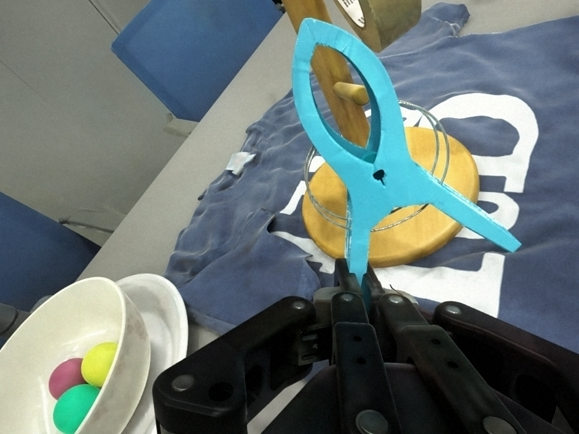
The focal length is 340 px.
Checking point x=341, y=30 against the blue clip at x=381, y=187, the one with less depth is point x=341, y=30.
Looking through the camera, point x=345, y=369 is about 3.2 in away.
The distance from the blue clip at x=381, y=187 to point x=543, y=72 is 12.5 in.
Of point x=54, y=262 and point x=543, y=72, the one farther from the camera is point x=54, y=262.
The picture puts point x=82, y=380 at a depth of 12.6 in.
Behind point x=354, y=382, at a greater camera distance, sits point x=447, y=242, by 7.5 in.
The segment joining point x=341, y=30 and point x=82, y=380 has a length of 14.5 in.
